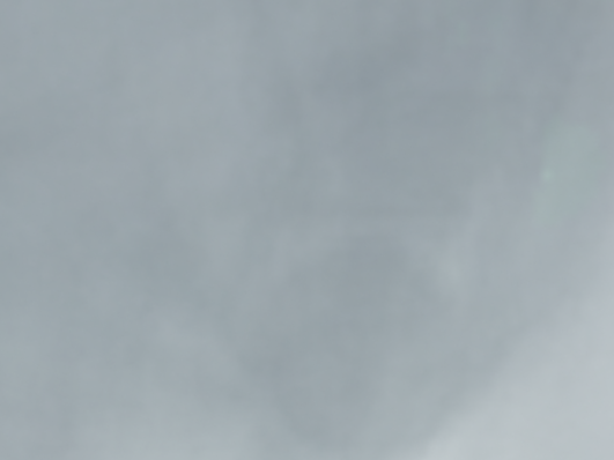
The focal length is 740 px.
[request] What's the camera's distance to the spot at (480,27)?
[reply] roughly 9.5 cm
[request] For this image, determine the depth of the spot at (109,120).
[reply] roughly 10.5 cm
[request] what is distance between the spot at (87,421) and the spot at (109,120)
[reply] roughly 5.0 cm
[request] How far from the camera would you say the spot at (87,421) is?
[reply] roughly 12.3 cm
